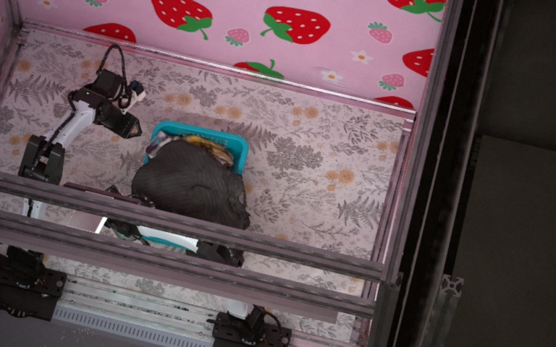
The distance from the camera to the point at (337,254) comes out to 313 centimetres.
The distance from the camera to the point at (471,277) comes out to 441 centimetres.
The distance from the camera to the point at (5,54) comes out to 473 centimetres.
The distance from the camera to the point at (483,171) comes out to 456 centimetres.
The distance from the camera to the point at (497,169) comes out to 456 centimetres.
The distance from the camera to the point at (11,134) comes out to 456 centimetres.
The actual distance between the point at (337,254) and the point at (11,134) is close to 168 centimetres.
